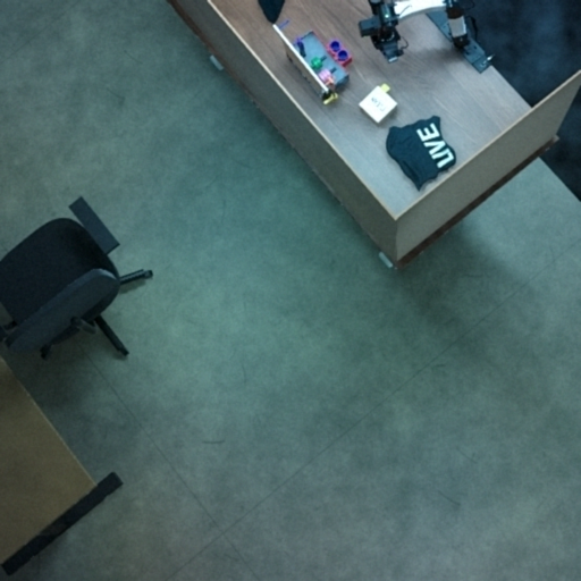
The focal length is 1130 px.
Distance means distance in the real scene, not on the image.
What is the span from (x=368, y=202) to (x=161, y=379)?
1708 mm

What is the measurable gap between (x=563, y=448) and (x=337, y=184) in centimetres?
162.3

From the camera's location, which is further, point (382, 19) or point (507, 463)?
point (507, 463)

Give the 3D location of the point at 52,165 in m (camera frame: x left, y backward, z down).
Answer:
(1.138, -5.428, -0.600)

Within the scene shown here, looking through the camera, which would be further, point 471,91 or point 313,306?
point 313,306

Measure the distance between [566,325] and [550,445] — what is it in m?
0.535

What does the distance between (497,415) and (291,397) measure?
3.009 ft

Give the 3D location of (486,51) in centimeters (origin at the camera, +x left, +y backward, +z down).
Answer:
(-91.2, -528.3, -111.3)

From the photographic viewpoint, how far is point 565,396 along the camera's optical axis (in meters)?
4.962

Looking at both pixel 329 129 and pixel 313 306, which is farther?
pixel 313 306

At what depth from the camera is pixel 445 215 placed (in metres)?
4.247

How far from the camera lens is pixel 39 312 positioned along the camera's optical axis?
4135mm

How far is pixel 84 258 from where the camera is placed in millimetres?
4820

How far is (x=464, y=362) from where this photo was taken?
503.8 centimetres

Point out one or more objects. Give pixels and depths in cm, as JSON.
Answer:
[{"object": "box", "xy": [370, 107], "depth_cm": 446.3}]

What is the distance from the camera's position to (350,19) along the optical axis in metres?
4.611

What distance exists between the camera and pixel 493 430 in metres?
4.970

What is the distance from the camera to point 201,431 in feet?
16.775
